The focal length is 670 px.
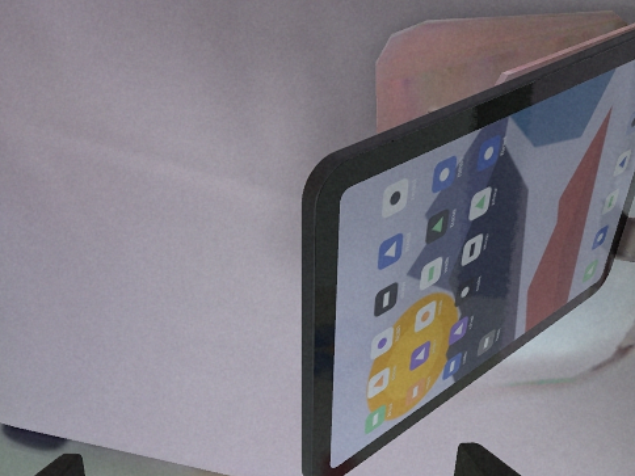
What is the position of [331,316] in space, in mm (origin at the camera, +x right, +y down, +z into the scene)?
(4, 24, 210)

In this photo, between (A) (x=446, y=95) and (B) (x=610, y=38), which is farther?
(A) (x=446, y=95)

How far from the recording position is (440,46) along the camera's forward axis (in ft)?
1.007

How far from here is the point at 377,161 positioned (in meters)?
0.192

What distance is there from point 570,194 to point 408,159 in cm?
11.5

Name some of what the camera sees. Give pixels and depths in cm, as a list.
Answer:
- pink tablet stand (465, 67): 31.2 cm
- small tablet (392, 227): 21.2 cm

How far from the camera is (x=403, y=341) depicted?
24.8cm

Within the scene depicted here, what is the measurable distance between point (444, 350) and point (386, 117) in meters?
0.116

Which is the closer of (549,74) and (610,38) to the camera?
(549,74)

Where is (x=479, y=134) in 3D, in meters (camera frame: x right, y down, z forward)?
(0.051, -0.033, 0.222)

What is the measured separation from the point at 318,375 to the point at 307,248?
5.0 cm

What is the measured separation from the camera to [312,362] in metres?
0.215

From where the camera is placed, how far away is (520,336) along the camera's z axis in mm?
319

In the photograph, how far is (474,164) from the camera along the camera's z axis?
22.8 cm

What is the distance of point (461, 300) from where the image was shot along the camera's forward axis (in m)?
0.264

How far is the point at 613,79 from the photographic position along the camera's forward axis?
0.880 ft

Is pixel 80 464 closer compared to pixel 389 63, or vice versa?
pixel 80 464

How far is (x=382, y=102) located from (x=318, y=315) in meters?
0.149
